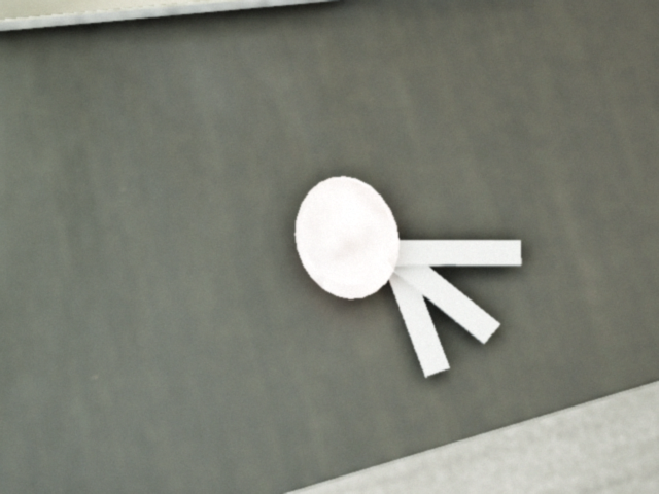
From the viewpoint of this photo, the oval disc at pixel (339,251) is 62.9 cm away.
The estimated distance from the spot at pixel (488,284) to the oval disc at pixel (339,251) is 7.9 cm.
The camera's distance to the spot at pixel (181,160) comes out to 67.9 cm.
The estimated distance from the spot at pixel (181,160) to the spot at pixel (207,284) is 6.4 cm.
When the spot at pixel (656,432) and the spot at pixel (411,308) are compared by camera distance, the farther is the spot at pixel (656,432).
